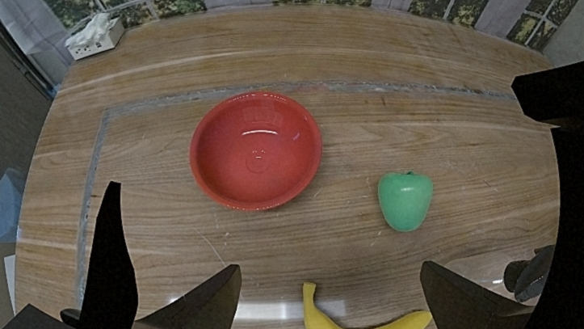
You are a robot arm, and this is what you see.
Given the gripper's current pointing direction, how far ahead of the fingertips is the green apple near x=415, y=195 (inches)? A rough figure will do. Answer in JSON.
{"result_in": 6}

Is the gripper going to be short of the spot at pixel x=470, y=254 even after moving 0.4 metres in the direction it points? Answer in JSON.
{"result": false}

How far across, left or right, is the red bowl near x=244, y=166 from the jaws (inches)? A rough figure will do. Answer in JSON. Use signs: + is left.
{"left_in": 4}

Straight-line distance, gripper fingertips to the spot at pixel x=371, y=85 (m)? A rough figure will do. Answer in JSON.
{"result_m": 0.38}

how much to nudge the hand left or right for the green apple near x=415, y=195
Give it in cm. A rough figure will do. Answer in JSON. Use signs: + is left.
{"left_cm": -11}

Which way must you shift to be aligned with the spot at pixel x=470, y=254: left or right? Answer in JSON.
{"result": "right"}

